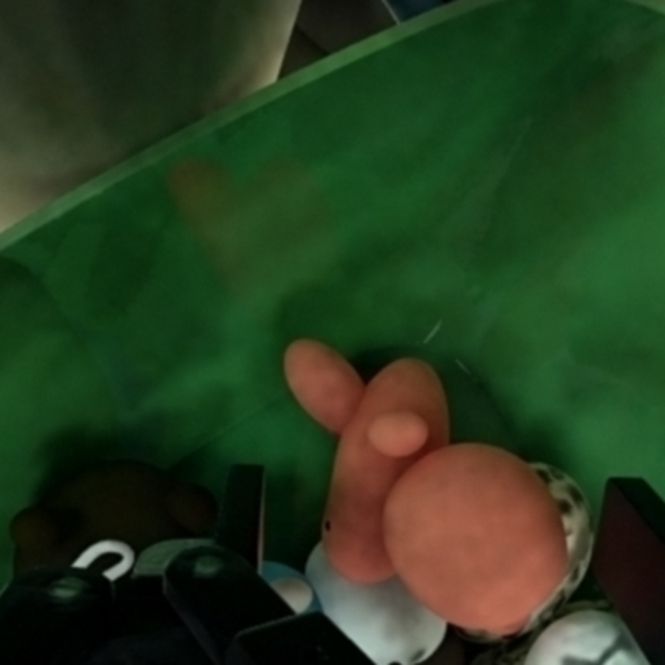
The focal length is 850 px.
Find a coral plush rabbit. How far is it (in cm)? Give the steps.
Location: (415, 486)
Edge pixels: (284, 368), (529, 617)
Span in the image = √((529 - 284)² + (617 - 368)²) = 349 px
Physical span ≈ 7.1 cm
Distance = focal length × physical span / span in the image = 850 × 7.1 / 349 = 17.3 cm
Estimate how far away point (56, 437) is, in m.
0.17
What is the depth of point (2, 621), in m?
0.10
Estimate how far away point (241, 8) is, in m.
0.10
